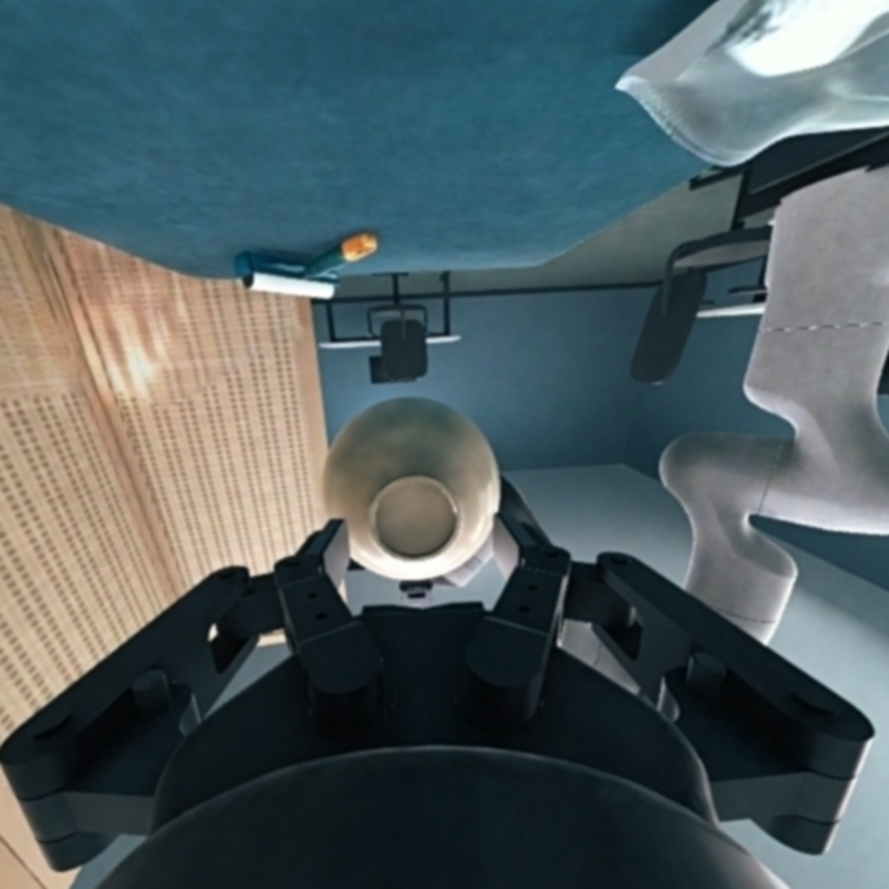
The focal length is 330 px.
Q1. How far up or down in the gripper frame must the TCP shift to be aligned with the surface at [768, 72]? Reply in plain English.
A1. From the hand camera's perspective, the surface at [768, 72] is offset from the gripper centerline by 20.8 cm up.

Q2. How far to go forward till I'm level with the beige bowl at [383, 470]? Reply in plain English.
A2. Ignoring sideways offset, the beige bowl is ahead of the fingertips along the gripper's axis by 2.4 cm.

Q3. Move the jaws to point at the beige bowl: how far each way? Reply in plain English.
A3. For a straight-on approach to the beige bowl, shift the end effector 1.9 cm left and 2.5 cm up.

Q4. Am I to the right of the surface at [768, 72], meaning I should slide left? Reply YES or NO.
A4. NO.

Q5. how far till the fingertips are even with the surface at [768, 72]
Reply in plain English.
A5. The remaining forward travel before the fingers are even with the surface at [768, 72] is 6.0 cm.

Q6. How do I reposition the tool tip sideways and up or down so it's aimed at the surface at [401, 464]? Reply in plain English.
A6. The lateral and vertical move bringing the gripper in line with the surface at [401, 464] is 0.9 cm left and 2.8 cm up.

